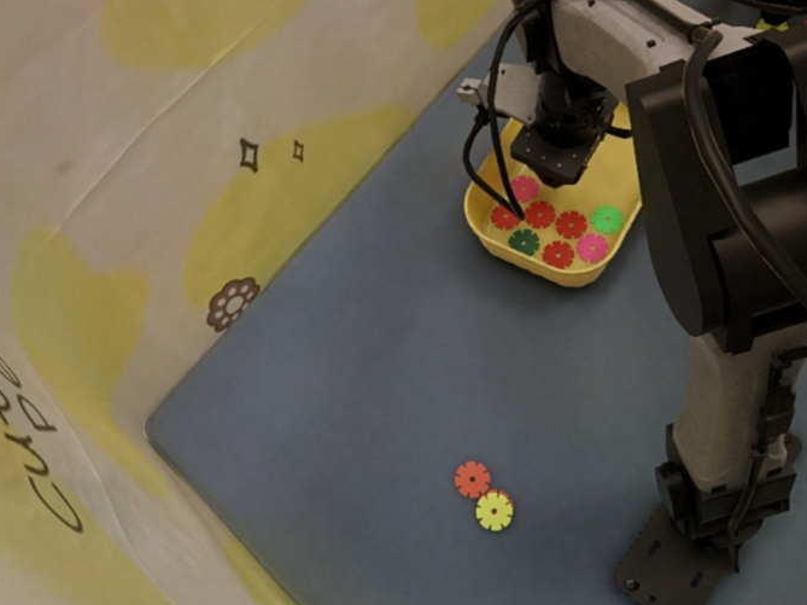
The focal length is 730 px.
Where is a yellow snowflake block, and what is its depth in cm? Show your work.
Pixel: (487, 504)
Edge pixels: (494, 492), (494, 529)
Span in pixels = 529 - 492 = 37 px
Physical span ≈ 3.2 cm
Distance from the camera = focal length · physical span / span in pixels = 730 · 3.2 / 37 = 63.1 cm
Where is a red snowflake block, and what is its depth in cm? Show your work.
Pixel: (480, 487)
Edge pixels: (472, 461), (472, 497)
Span in pixels = 497 - 461 = 36 px
Physical span ≈ 3.3 cm
Distance from the camera = focal length · physical span / span in pixels = 730 · 3.3 / 36 = 66.9 cm
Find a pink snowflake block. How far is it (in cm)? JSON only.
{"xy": [588, 252], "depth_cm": 76.3}
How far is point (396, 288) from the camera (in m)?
0.79
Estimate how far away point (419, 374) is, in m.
0.75
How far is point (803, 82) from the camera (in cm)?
31.3
